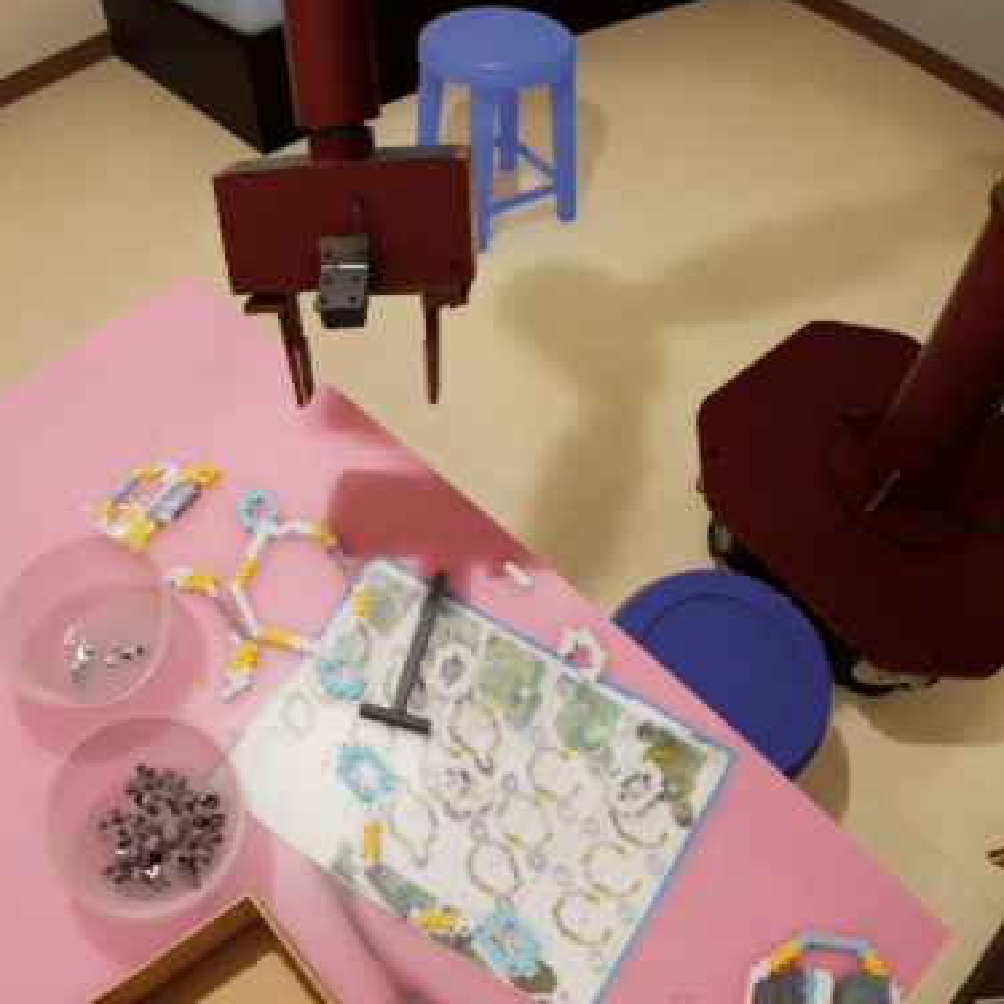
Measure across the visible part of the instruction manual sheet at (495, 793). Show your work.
Physical size ≈ 29.7 cm
Edge pixels: (292, 673), (663, 892)
Apparent size = sqrt((663 - 292)^2 + (892 - 673)^2) = 431 px
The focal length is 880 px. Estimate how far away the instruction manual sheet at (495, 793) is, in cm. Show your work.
Distance = focal length * physical size / apparent size = 880 * 29.7 / 431 = 60.6 cm
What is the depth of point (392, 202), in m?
0.45
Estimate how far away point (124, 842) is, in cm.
54.3
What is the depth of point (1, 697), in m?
0.62
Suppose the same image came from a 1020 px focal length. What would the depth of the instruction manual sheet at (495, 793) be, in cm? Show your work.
Distance = focal length * physical size / apparent size = 1020 * 29.7 / 431 = 70.3 cm
